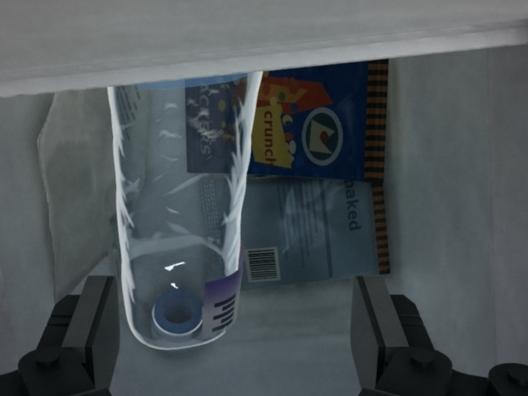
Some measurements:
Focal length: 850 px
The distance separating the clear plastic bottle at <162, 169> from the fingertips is twelve centimetres.
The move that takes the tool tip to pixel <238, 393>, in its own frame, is zero centimetres to the right, fourteen centimetres down and seventeen centimetres forward.
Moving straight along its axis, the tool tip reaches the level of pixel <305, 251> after twenty-three centimetres.
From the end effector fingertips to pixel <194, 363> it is twenty-five centimetres.
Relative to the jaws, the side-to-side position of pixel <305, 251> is four centimetres to the right.
